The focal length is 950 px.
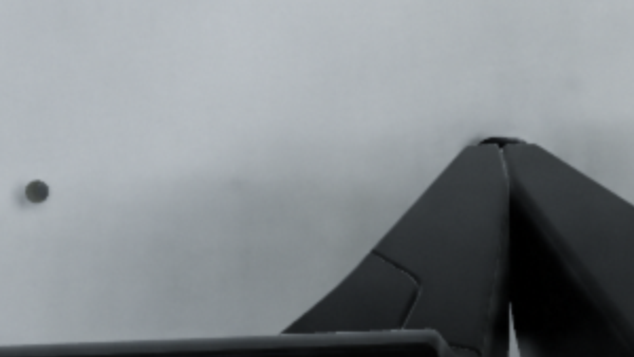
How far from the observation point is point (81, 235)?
0.143 metres

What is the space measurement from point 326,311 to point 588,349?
0.020 meters

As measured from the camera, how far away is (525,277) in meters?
0.092

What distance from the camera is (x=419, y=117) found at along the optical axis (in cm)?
13.6

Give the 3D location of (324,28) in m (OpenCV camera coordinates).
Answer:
(0.001, -0.022, 0.137)

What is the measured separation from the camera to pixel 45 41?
142mm

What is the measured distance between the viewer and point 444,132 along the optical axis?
5.33 inches

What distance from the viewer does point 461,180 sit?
0.095 m

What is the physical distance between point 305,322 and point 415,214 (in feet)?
0.074

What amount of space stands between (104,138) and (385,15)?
0.145ft

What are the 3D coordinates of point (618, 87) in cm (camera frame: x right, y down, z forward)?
(4.3, -1.3, 13.2)

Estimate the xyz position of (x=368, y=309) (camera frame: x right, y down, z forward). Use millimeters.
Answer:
(4, 9, 68)

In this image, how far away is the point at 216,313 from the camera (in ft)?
0.463

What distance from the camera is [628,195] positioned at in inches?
5.23

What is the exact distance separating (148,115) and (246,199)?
19mm

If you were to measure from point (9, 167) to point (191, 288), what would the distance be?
3.2 cm

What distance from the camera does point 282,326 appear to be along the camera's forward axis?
5.51 inches
